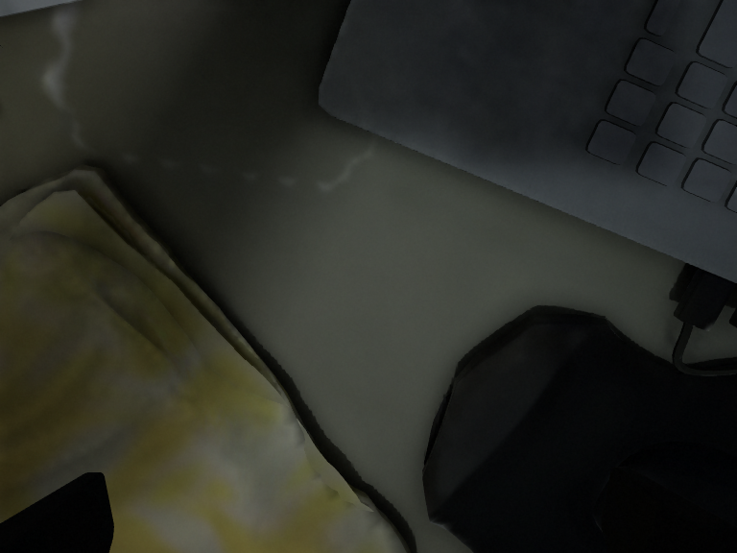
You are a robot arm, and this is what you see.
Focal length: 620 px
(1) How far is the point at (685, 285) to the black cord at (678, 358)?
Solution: approximately 3.1 centimeters
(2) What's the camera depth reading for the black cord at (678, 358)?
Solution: approximately 26.1 centimeters
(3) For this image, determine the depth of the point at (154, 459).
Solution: approximately 25.3 centimeters
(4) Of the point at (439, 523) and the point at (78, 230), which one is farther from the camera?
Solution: the point at (439, 523)
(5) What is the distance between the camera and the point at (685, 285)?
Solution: approximately 26.6 centimeters
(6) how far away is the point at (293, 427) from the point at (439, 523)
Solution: approximately 8.2 centimeters
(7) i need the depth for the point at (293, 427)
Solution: approximately 26.4 centimeters
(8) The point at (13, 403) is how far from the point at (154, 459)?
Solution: approximately 5.7 centimeters
